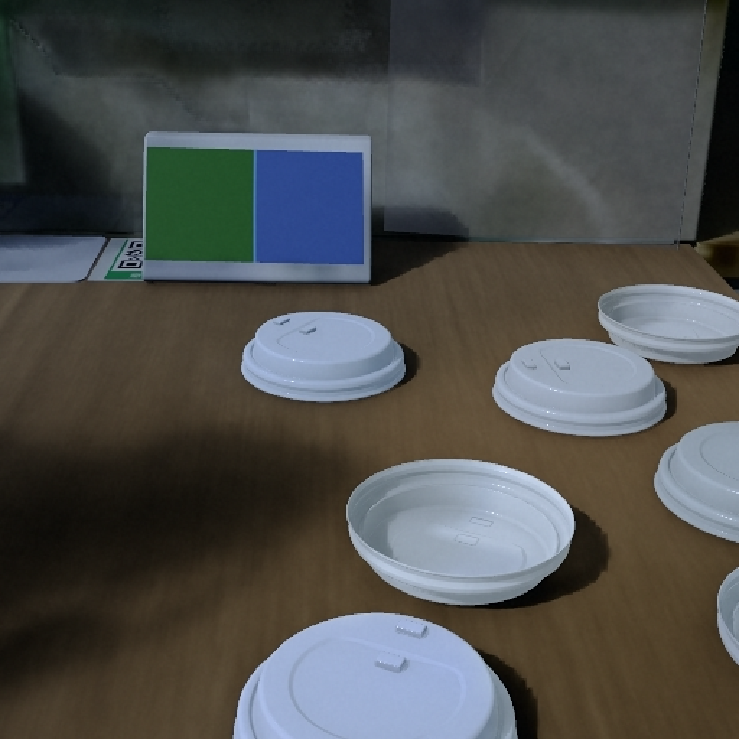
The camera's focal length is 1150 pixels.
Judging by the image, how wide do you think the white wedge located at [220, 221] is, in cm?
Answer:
Approximately 8.9 cm
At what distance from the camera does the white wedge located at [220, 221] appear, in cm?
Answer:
Approximately 68.6 cm
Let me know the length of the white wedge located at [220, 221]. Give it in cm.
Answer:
Approximately 13.6 cm
